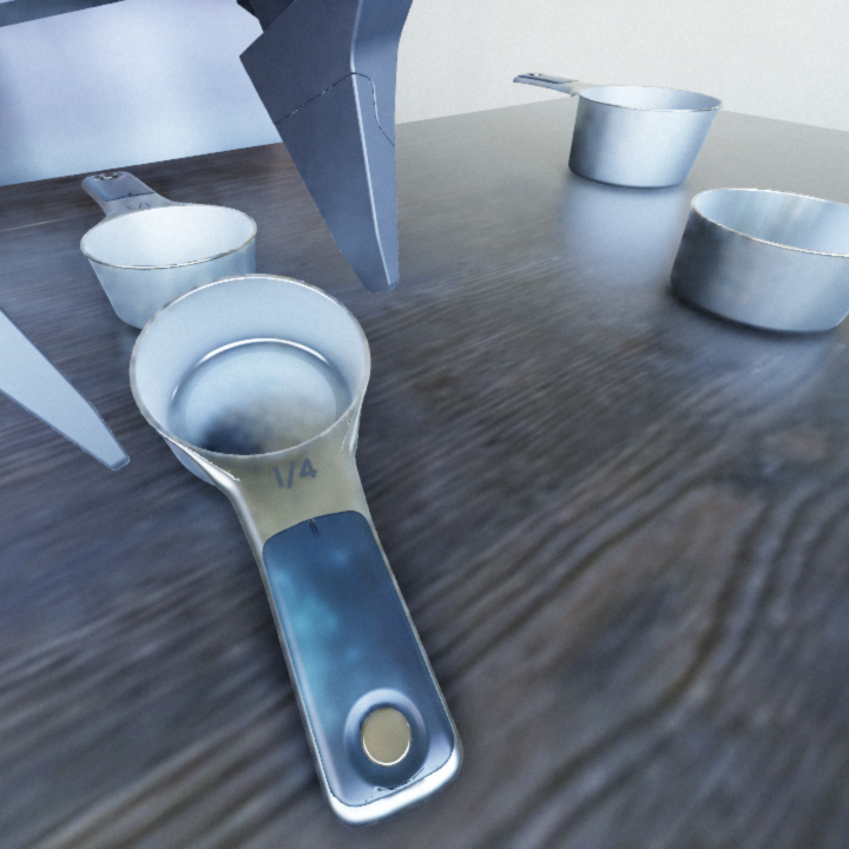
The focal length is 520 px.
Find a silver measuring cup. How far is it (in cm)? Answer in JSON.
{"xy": [287, 459], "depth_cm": 11.8}
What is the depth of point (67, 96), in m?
0.389
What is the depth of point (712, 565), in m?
0.125
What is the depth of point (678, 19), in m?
1.108
